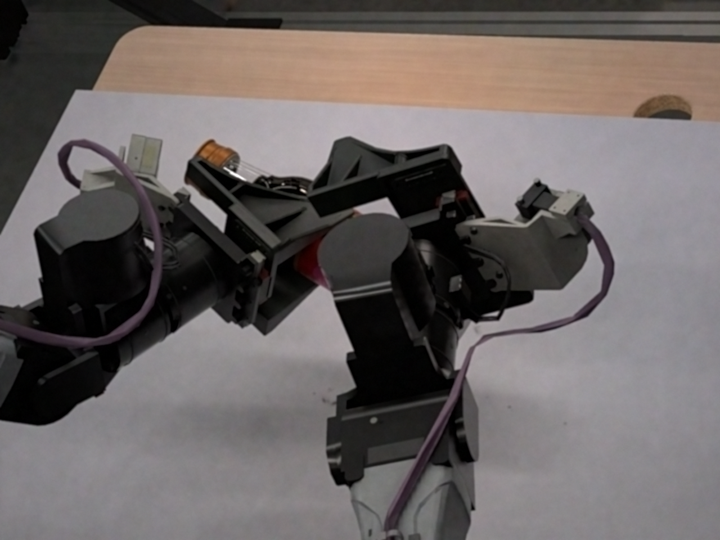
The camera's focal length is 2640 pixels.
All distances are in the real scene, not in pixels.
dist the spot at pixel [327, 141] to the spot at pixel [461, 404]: 0.70 m
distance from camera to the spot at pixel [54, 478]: 2.08 m
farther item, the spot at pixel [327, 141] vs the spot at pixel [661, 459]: The spot at pixel [327, 141]
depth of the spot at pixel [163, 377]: 2.11 m
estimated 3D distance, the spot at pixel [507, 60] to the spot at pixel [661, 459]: 0.48 m
